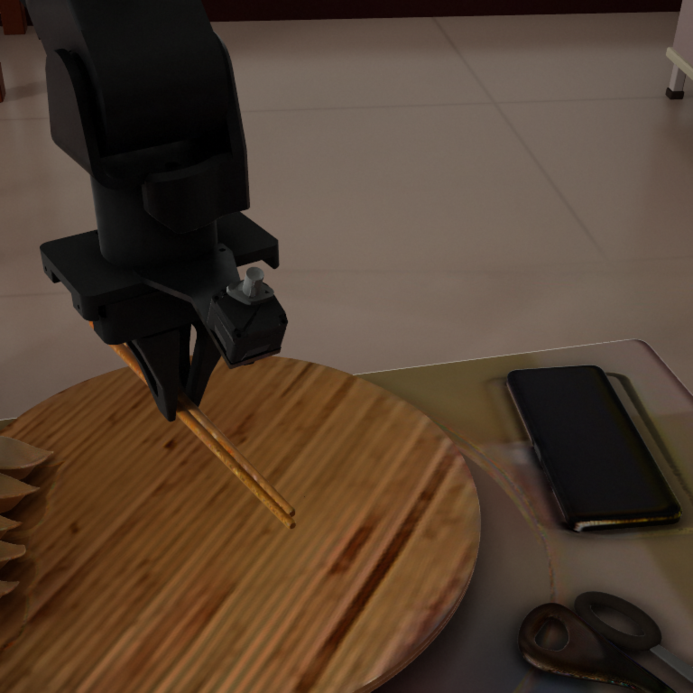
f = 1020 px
does the camera sit more than 100cm from the black mobile touchscreen at <587, 486>
Yes or no?
No
Camera distance of the wooden chopsticks at <254, 471>? In cm, please.
48.7cm from the camera.
Estimate, in the real 3D scene, the distance from the wooden chopstick at <282, 517> to the black mobile touchscreen at <587, 486>. In cm, please.
That's roughly 29.0cm.
Hey, which is nearer the camera, the wooden chopstick at <282, 517> or the black handled scissors at <583, 652>?
The wooden chopstick is closer to the camera.
Find the distance between point <219, 417> and the camera. In cm, please.
That's 71.7cm.
